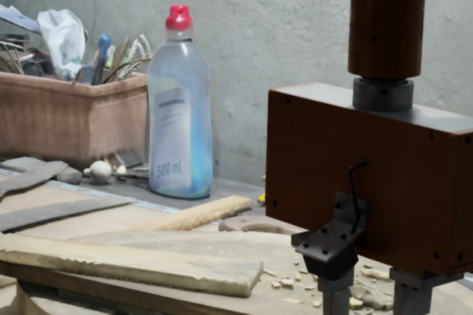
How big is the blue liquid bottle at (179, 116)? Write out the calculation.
Actual span ≈ 18.6 cm
Edge pixels: (178, 39), (181, 197)
Apparent span = √((181 - 178)² + (197 - 39)²) = 158 px
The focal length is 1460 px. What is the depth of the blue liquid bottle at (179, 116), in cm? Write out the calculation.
Depth = focal length · actual span / apparent span = 1460 · 18.6 / 158 = 171.9 cm
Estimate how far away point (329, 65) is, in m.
1.70
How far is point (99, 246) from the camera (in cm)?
125.5
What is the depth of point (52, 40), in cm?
183.9
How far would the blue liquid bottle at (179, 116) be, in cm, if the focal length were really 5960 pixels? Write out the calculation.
Depth = focal length · actual span / apparent span = 5960 · 18.6 / 158 = 701.6 cm
